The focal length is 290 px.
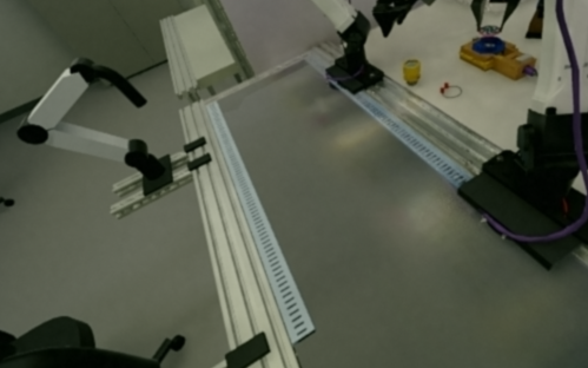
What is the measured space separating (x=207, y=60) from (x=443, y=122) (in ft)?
3.545

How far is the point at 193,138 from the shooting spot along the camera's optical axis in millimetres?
944

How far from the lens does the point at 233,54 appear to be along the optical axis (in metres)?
1.172

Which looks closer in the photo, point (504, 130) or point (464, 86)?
point (504, 130)

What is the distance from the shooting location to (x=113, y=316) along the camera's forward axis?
63.20 inches

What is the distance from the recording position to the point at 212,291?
1.489 meters

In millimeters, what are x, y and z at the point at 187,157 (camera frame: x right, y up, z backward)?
(-298, 84, -919)

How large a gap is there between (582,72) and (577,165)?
131 mm

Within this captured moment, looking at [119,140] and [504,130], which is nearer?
[504,130]

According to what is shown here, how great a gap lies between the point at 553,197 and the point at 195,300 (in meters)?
1.471

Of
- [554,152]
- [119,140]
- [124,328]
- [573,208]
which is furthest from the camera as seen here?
[124,328]

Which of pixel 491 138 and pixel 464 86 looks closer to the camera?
pixel 491 138

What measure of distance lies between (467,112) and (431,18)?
1.821 ft

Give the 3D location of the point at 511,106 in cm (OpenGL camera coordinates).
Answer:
(50.0, 17.8, -59.5)

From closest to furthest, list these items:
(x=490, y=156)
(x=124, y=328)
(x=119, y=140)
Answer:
1. (x=490, y=156)
2. (x=119, y=140)
3. (x=124, y=328)

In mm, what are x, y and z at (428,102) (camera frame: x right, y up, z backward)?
(349, 212, -699)

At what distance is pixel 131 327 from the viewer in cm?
153.0

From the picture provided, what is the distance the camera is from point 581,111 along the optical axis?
0.332 metres

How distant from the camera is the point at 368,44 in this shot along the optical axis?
0.987m

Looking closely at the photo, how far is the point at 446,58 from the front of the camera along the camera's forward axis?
789 mm

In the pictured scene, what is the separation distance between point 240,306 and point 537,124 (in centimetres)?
54.9

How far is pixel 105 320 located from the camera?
1.610 m

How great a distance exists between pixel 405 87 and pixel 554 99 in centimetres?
45.7
